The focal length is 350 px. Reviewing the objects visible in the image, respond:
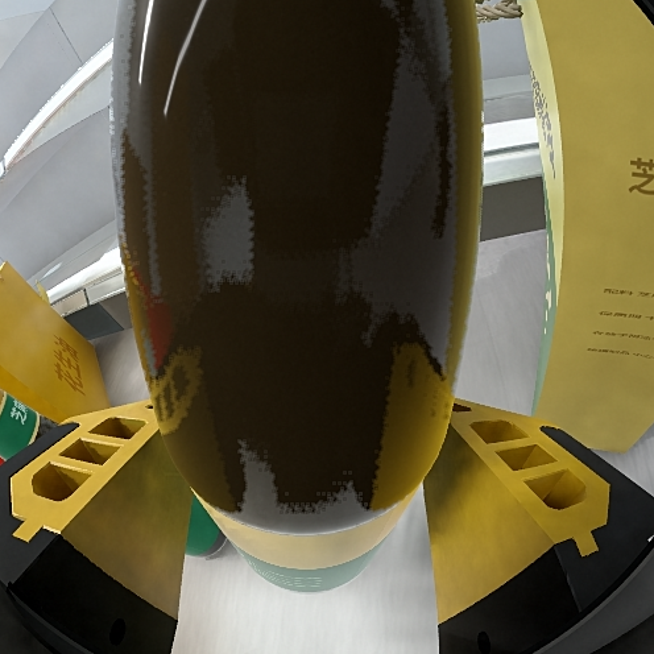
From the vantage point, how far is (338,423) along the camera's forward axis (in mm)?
36

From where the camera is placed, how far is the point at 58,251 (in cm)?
89.0

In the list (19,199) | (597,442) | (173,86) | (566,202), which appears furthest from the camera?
(19,199)

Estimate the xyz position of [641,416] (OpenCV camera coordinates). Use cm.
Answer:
(19.7, 5.7, 15.1)

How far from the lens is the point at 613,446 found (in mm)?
189

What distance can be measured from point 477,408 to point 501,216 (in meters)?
0.369

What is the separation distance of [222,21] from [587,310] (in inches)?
6.27

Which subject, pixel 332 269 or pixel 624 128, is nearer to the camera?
pixel 332 269

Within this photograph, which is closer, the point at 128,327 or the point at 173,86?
the point at 173,86

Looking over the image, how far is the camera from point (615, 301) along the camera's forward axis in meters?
0.109

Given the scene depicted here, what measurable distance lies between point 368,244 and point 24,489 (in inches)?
2.54

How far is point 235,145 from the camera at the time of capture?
0.85 inches

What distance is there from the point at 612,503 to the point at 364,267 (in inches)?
2.21

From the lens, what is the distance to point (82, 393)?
0.394m

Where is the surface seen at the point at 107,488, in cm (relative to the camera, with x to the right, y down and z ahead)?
(-3.7, 2.8, 4.6)

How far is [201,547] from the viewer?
0.786 ft

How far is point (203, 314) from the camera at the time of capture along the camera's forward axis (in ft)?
0.097
